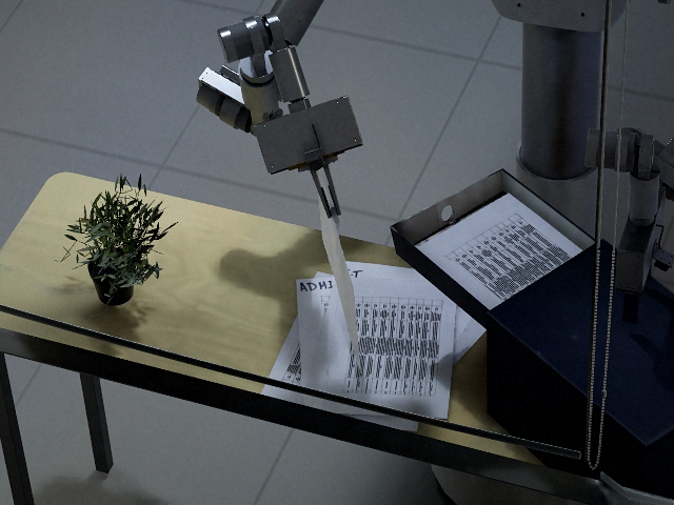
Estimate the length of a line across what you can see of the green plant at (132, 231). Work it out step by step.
True size ≈ 16.9 cm
Edges: (88, 270), (158, 209)
Size in pixels = √((158 − 88)² + (270 − 209)²) = 93 px
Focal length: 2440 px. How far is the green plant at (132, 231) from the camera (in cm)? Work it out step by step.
Distance from the camera = focal length × true size / size in pixels = 2440 × 16.9 / 93 = 443.4 cm
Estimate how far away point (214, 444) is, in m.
5.212
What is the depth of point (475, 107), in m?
5.925
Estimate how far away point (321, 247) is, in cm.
453.5
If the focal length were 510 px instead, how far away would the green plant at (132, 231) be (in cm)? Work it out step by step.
Distance from the camera = focal length × true size / size in pixels = 510 × 16.9 / 93 = 92.7 cm
